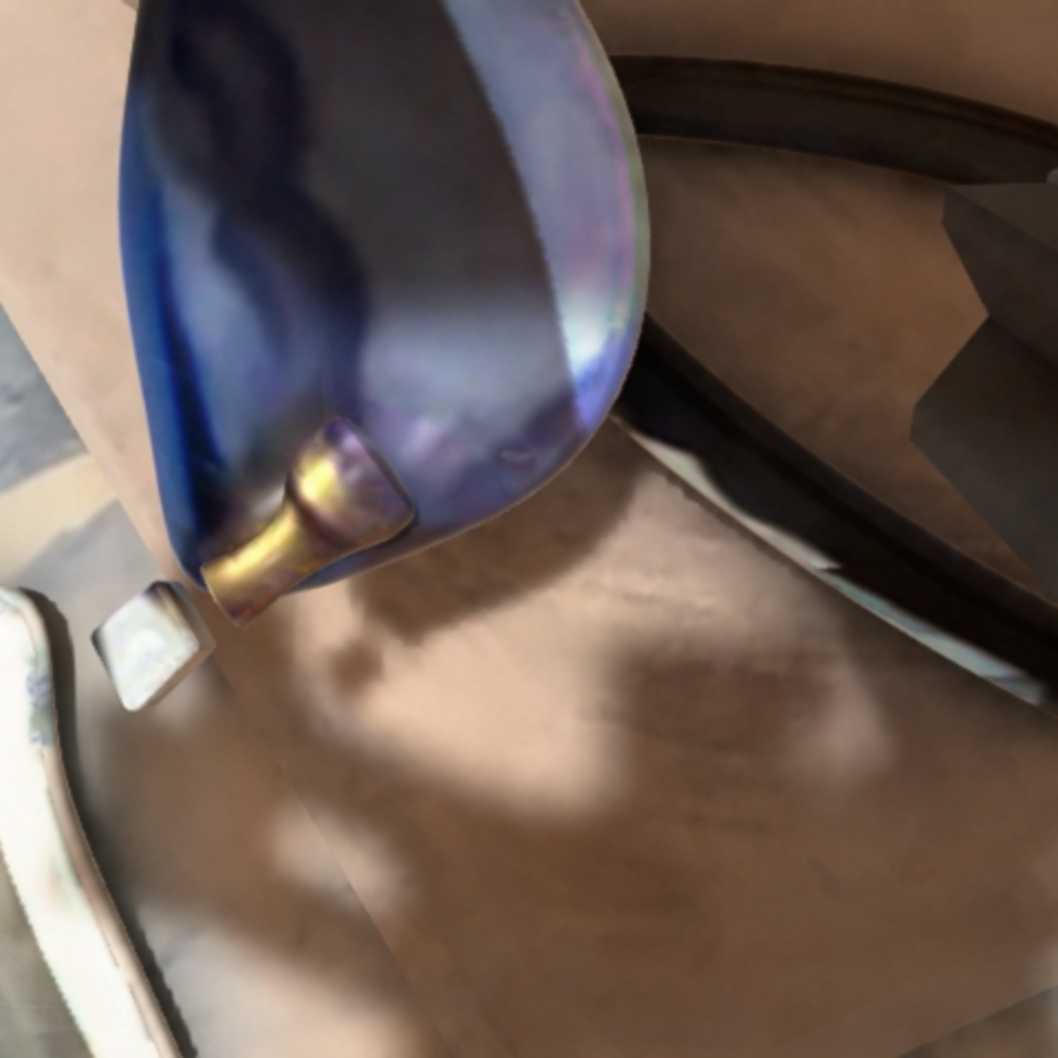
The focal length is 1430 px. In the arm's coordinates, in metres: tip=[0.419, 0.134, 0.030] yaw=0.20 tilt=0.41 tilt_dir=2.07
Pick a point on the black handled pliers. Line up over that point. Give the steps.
Black handled pliers: pixel (1034, 627)
Spot straight below the gripper: (386, 291)
Gap right in the picture ≈ 0.084 m
Gap up in the picture ≈ -0.045 m
Picture right, in the arm's axes = (cos(yaw), sin(yaw)) = (cos(0.20), sin(0.20)) = (0.980, 0.199)
Picture up, in the arm's axes = (-sin(yaw), cos(yaw)) = (-0.199, 0.980)
Move = gap right × picture right + gap up × picture up = 0.084 × (0.980, 0.199) + (-0.045) × (-0.199, 0.980) = (0.091, -0.027) m
Goal = tip + move = (0.419, 0.134) + (0.091, -0.027) = (0.510, 0.107) m
Length of the move = √(0.091² + (-0.027)²) = 0.095 m
Lined up before the move (within 0.02 m)? 0.095 ≥ 0.02, so no
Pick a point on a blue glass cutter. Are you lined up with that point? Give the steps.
Blue glass cutter: pixel (450, 203)
Spot straight below the gripper: (386, 291)
Gap right in the picture ≈ 0.006 m
Gap up in the picture ≈ 0.008 m
Picture right, in the arm's axes = (cos(yaw), sin(yaw)) = (cos(0.20), sin(0.20)) = (0.980, 0.199)
Picture up, in the arm's axes = (-sin(yaw), cos(yaw)) = (-0.199, 0.980)
Move = gap right × picture right + gap up × picture up = 0.006 × (0.980, 0.199) + 0.008 × (-0.199, 0.980) = (0.004, 0.009) m
Goal = tip + move = (0.419, 0.134) + (0.004, 0.009) = (0.423, 0.143) m
Length of the move = √(0.004² + 0.009²) = 0.010 m
Lined up (within 0.02 m)? 0.010 < 0.02, so yes
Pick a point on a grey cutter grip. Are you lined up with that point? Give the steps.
Grey cutter grip: pixel (58, 973)
Spot straight below the gripper: (386, 291)
Gap right in the picture ≈ -0.067 m
Gap up in the picture ≈ -0.100 m
Picture right, in the arm's axes = (cos(yaw), sin(yaw)) = (cos(0.20), sin(0.20)) = (0.980, 0.199)
Picture up, in the arm's axes = (-sin(yaw), cos(yaw)) = (-0.199, 0.980)
Move = gap right × picture right + gap up × picture up = -0.067 × (0.980, 0.199) + (-0.100) × (-0.199, 0.980) = (-0.046, -0.111) m
Goal = tip + move = (0.419, 0.134) + (-0.046, -0.111) = (0.373, 0.023) m
Length of the move = √((-0.046)² + (-0.111)²) = 0.120 m
Lined up (within 0.02 m)? 0.120 ≥ 0.02, so no
